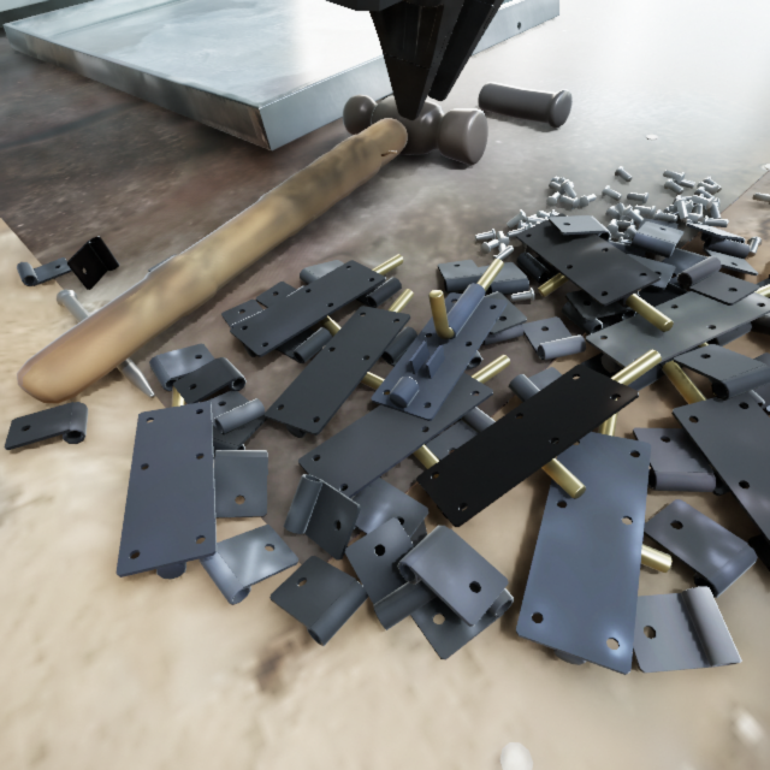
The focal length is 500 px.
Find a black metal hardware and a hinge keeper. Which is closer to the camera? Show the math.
Black metal hardware: at (499, 448), depth ≈ 17.0 cm
Hinge keeper: at (324, 615), depth ≈ 14.2 cm
Compare the depths: 14.2 < 17.0
Closer to the camera: hinge keeper
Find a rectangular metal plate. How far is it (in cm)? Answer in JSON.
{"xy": [373, 442], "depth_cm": 18.4}
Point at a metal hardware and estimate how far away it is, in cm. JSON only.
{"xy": [445, 349], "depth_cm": 21.2}
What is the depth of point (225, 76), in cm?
51.6
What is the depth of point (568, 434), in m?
0.161
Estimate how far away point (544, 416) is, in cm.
17.2
